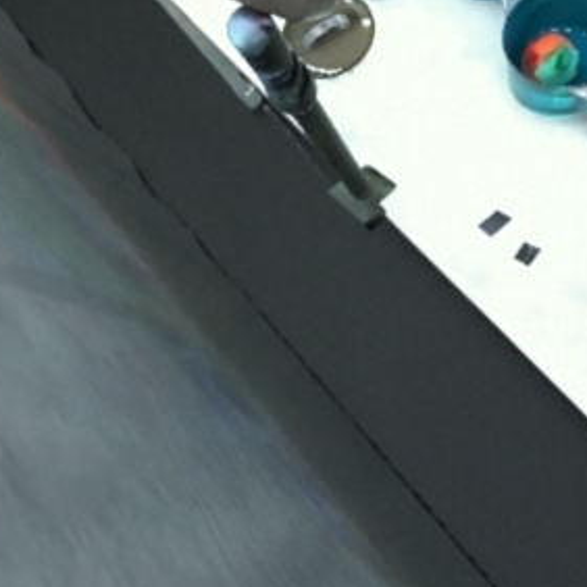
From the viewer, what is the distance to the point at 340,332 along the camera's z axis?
4.967ft

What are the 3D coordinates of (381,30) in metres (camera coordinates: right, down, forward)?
(0.102, -0.304, 0.768)

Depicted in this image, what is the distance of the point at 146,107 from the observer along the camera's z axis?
175.9cm

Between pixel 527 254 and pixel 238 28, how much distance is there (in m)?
0.41

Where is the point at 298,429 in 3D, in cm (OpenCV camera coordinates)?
(0.8, 18.9, 102.2)

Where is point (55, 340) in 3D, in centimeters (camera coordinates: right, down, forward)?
(-20.3, 3.7, 60.4)

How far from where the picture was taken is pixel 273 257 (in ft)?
5.21

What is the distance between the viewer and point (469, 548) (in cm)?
137.5

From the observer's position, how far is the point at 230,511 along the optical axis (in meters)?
0.64

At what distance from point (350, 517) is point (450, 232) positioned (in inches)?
15.74

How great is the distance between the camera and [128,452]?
0.56 metres

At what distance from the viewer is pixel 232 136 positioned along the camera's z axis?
1671 mm

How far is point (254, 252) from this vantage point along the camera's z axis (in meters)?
1.60

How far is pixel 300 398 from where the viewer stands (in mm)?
1191

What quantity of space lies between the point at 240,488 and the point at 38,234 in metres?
0.34
